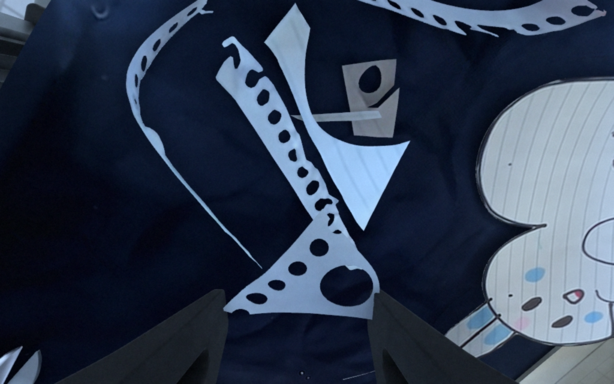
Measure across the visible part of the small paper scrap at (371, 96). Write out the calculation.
Real span: about 3.2 cm
Endpoints: (368, 61), (376, 137)
Apparent span = sqrt((376 - 368)^2 + (137 - 61)^2) = 76 px
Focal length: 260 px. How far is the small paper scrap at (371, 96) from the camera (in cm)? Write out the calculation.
Distance from the camera = focal length * real span / apparent span = 260 * 3.2 / 76 = 10.9 cm
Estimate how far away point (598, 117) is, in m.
0.12
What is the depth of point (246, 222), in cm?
13.0
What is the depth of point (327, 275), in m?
0.14
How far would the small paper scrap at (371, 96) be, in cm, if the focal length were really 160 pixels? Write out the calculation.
Distance from the camera = focal length * real span / apparent span = 160 * 3.2 / 76 = 6.7 cm
